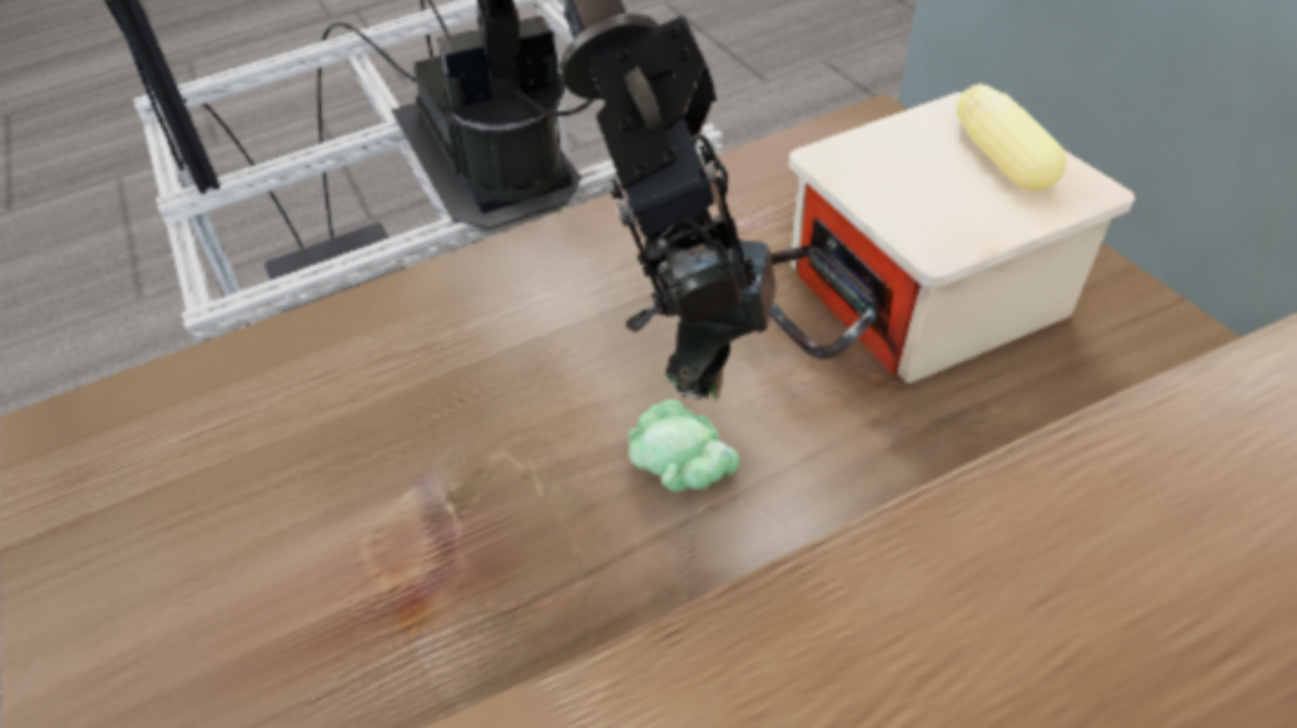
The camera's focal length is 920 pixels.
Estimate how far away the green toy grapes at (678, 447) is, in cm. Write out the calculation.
Real size: about 6.0 cm
Opposite edges: (643, 413), (712, 481)
Apparent size = sqrt((712 - 643)^2 + (481 - 413)^2) = 97 px
Depth = focal length * real size / apparent size = 920 * 6.0 / 97 = 56.9 cm
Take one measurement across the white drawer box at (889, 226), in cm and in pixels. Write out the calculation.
Real size: about 20.9 cm
Opposite edges: (796, 174), (1060, 321)
Apparent size = sqrt((1060 - 796)^2 + (321 - 174)^2) = 302 px
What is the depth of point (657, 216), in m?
0.397
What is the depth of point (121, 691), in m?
0.528
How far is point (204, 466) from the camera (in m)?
0.637
